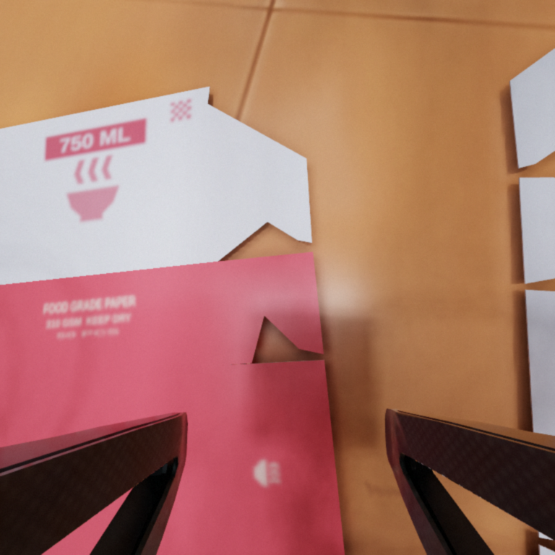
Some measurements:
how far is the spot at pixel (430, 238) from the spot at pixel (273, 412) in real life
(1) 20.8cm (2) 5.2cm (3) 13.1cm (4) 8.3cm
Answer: 3
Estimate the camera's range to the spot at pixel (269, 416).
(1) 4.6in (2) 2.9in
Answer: 1
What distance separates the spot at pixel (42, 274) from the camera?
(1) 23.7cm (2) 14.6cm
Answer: 2
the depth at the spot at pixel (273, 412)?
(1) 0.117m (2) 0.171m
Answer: 1
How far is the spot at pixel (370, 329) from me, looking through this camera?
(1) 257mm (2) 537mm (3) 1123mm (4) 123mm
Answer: 4
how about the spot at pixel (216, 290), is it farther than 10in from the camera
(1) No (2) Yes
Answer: 1
